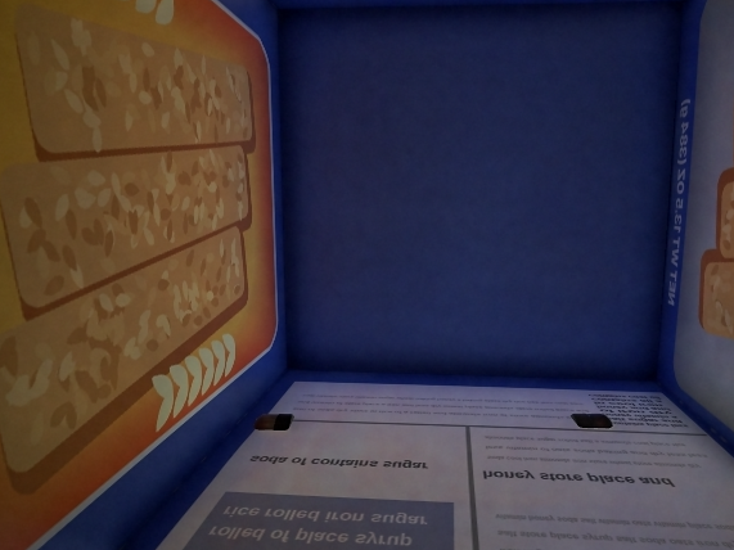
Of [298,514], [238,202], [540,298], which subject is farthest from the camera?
[540,298]

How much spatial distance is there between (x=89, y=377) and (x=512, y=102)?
0.10 metres

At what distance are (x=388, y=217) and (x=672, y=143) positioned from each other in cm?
6.8

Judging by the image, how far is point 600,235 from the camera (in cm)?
12.3

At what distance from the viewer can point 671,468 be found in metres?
0.09

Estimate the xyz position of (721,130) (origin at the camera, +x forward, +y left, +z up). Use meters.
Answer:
(0.098, -0.068, 0.028)

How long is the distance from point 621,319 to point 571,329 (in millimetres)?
12

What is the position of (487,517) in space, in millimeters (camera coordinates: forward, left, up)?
(75, -17, -34)

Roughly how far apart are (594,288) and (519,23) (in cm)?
6.4

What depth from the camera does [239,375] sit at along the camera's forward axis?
109 mm

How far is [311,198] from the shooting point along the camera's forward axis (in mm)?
132

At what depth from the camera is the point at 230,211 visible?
104 mm

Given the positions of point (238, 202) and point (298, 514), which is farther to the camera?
point (238, 202)

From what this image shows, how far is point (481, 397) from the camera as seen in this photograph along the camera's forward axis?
11.9cm

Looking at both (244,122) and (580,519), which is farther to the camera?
(244,122)

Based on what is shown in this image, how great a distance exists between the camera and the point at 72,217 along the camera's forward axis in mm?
61

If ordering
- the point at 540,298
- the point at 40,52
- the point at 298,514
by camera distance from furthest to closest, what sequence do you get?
the point at 540,298 → the point at 298,514 → the point at 40,52

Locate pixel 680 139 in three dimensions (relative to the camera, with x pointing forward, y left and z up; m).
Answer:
(0.116, -0.071, 0.031)

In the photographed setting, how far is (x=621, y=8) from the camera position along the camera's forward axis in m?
0.12

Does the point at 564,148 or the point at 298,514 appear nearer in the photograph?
the point at 298,514

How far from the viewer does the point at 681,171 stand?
115mm

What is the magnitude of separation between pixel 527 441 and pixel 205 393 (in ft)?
0.19

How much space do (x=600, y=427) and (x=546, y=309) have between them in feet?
0.11
